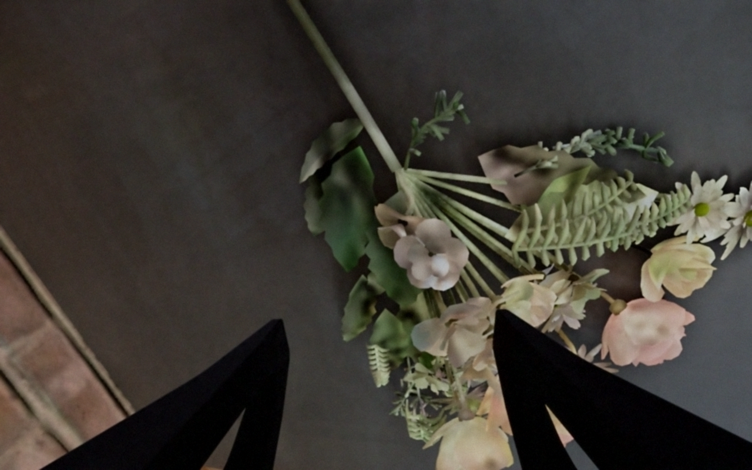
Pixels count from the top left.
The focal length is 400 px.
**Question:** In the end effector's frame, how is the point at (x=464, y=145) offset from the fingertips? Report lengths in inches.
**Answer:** 1.6 to the right, then 0.8 up, then 4.4 forward

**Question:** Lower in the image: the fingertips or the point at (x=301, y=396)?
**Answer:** the point at (x=301, y=396)

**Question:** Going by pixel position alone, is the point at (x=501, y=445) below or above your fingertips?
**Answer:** below

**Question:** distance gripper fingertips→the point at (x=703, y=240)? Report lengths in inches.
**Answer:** 5.9

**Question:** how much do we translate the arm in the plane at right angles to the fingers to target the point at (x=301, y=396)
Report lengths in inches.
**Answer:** 2.7 to the left, then 8.4 down

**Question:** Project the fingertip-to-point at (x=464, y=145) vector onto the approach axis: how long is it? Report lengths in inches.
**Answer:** 4.4

